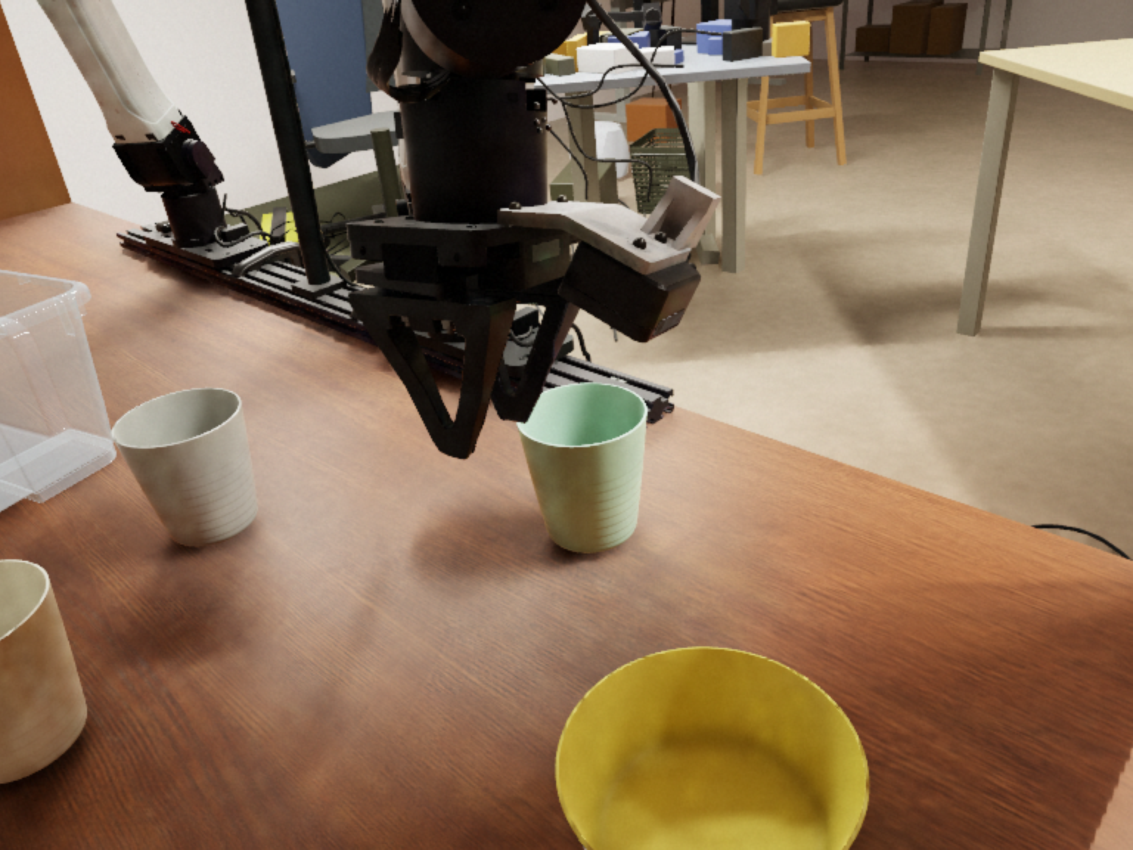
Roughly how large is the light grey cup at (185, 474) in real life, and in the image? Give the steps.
Actual size ~ 10.3 cm
Endpoints: (171, 392), (198, 546)
Apparent size = sqrt((198 - 171)**2 + (546 - 392)**2) = 156 px
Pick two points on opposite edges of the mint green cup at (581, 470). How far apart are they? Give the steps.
Actual size ~ 10.3 cm
Endpoints: (581, 383), (581, 551)
Apparent size = 551 - 383 = 168 px
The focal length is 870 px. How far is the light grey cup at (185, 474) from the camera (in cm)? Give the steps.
Depth = focal length * actual size / apparent size = 870 * 10.3 / 156 = 57.4 cm
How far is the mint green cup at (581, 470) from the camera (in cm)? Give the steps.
Depth = focal length * actual size / apparent size = 870 * 10.3 / 168 = 53.3 cm
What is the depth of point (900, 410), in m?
2.103
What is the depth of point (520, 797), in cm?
38.4
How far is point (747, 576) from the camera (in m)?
0.500
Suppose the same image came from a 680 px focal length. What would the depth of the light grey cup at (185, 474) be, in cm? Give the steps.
Depth = focal length * actual size / apparent size = 680 * 10.3 / 156 = 44.9 cm
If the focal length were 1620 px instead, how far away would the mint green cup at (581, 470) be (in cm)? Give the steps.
Depth = focal length * actual size / apparent size = 1620 * 10.3 / 168 = 99.3 cm
